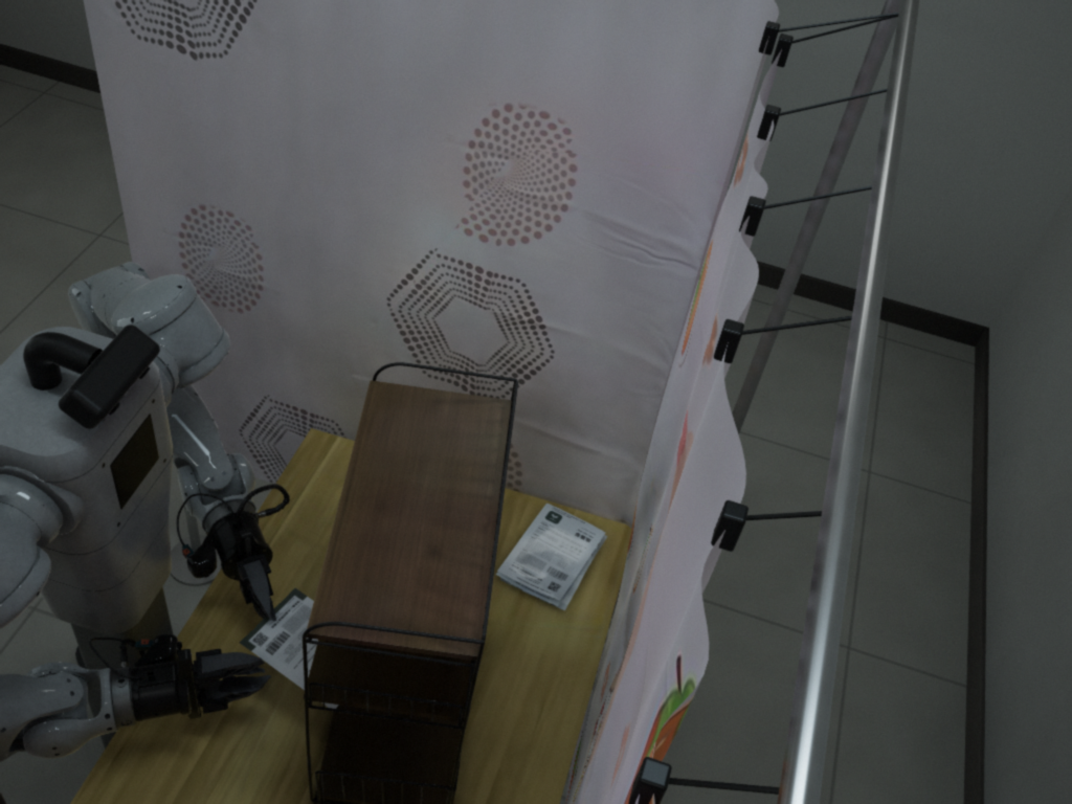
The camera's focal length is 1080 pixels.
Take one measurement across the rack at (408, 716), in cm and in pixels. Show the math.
Physical size ≈ 19.1 cm
Edge pixels: (320, 577), (490, 601)
Size in pixels = √((490 − 320)² + (601 − 577)²) = 172 px
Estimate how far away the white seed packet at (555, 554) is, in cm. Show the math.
Physical size ≈ 11.2 cm
Edge pixels: (524, 534), (579, 570)
Size in pixels = √((579 − 524)² + (570 − 534)²) = 66 px
Depth = focal length × physical size ÷ size in pixels = 1080 × 11.2 ÷ 66 = 183.3 cm
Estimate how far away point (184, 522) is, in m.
2.63
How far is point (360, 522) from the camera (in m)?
1.25
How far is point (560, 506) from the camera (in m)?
1.86
